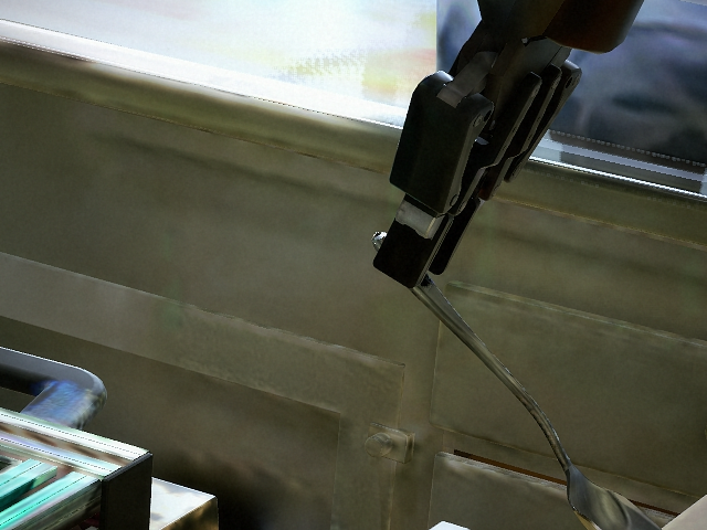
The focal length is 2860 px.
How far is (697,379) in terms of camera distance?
193.3 cm

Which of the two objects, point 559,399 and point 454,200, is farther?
point 559,399

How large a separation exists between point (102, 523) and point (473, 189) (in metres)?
0.242

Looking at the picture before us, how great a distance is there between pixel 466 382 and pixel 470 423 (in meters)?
0.030

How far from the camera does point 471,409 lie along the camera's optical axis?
2.031 meters

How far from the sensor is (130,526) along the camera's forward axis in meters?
1.307

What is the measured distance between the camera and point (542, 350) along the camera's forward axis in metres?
1.989

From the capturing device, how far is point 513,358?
200.3 cm

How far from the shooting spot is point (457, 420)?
6.689 feet

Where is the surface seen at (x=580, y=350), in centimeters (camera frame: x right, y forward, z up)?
(15.7, 197.4, -5.9)

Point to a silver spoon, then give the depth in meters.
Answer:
(600, 507), 1.219 meters

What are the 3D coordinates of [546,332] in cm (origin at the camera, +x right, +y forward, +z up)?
(13.4, 198.5, -4.7)

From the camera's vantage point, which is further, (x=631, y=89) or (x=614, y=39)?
(x=631, y=89)

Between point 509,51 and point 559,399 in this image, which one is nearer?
point 509,51

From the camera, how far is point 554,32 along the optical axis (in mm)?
1141

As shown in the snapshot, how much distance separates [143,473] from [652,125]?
0.740m

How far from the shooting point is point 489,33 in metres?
1.146

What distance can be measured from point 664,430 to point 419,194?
0.825m
